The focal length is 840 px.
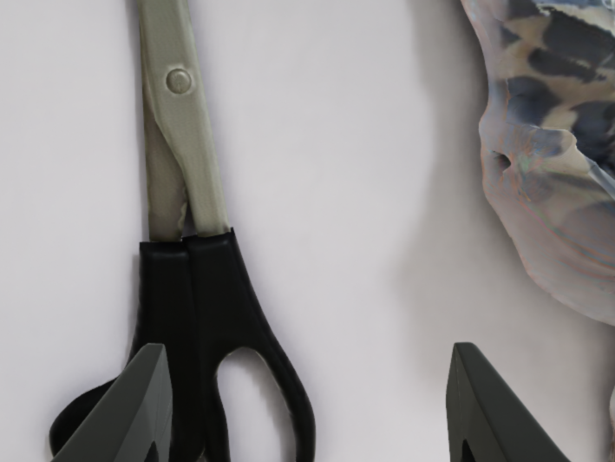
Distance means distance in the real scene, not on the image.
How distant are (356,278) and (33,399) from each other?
0.093m

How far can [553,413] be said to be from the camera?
10.05 inches

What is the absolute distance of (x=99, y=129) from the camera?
0.207 metres

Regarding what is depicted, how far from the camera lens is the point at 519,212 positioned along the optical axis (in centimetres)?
19.5

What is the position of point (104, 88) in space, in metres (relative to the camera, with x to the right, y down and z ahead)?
(-0.049, -0.035, 0.204)

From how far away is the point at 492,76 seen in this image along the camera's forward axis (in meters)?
0.201

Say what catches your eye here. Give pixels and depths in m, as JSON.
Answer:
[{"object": "black handled scissors", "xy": [202, 326], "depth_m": 0.215}]

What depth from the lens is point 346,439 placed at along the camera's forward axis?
0.807 feet

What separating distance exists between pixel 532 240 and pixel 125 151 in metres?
0.101

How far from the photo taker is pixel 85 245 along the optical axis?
21.5cm

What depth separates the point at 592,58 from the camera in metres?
0.180

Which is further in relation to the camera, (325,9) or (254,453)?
(254,453)

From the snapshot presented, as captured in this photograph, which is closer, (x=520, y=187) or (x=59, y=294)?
(x=520, y=187)

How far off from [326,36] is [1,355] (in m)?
0.118

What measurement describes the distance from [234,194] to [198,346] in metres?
0.041

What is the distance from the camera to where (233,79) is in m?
0.209

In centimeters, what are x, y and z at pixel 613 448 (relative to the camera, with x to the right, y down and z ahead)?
(9.3, 6.6, 25.5)
